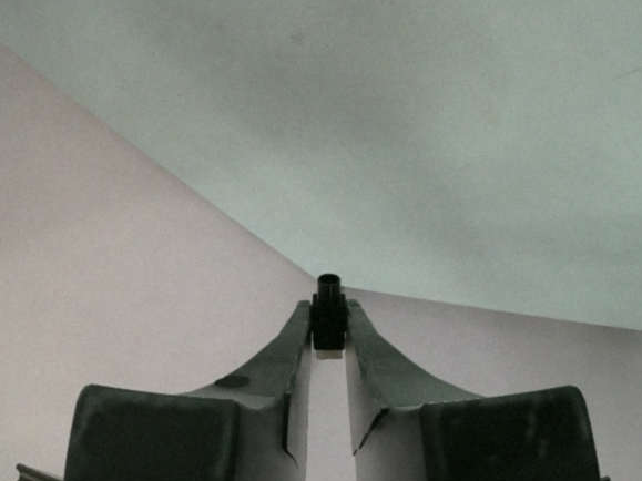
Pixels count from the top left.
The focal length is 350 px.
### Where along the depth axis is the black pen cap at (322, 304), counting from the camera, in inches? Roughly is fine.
around 5 in

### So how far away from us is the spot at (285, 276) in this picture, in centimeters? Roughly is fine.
around 80 cm

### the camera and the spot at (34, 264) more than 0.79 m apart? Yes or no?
no

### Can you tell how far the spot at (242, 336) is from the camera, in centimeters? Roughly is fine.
around 72 cm

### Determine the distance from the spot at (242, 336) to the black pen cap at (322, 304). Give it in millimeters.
around 638 mm

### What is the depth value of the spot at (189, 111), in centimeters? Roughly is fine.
around 38 cm

